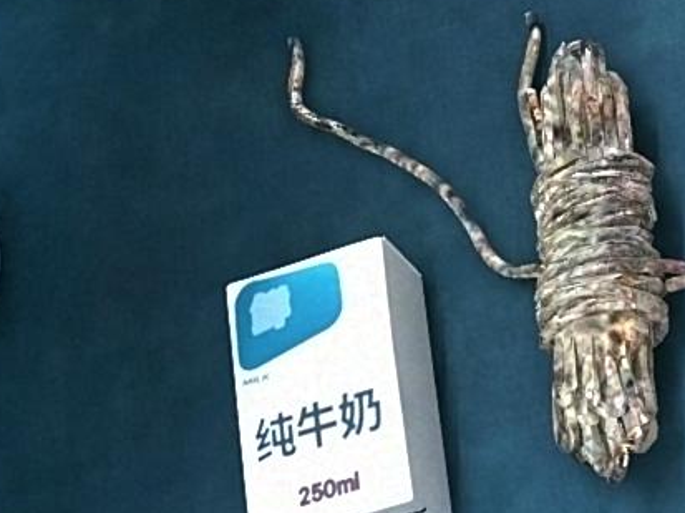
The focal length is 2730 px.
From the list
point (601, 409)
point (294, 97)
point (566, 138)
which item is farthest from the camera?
point (294, 97)

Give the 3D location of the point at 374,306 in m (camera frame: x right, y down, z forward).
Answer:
(0.012, 0.018, 1.006)

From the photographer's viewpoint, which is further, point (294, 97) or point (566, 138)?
point (294, 97)

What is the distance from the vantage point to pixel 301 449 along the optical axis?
3.262 feet

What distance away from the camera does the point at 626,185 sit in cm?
98.9

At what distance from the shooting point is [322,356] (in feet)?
3.301

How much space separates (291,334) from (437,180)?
0.093 m

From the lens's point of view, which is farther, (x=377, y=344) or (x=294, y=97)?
(x=294, y=97)

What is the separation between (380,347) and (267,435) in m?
0.053

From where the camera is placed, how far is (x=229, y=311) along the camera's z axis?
1033 mm

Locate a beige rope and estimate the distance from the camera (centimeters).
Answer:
[594, 171], 99.1 centimeters

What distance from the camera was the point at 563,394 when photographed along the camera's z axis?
96.7cm

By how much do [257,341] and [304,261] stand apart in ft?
0.114

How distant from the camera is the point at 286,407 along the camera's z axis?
1.004 m

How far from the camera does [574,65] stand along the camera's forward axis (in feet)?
3.351

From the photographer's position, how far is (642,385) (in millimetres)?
964

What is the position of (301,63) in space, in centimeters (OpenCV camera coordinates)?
(-1.7, -7.8, 111.2)

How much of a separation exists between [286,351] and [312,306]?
0.019 metres
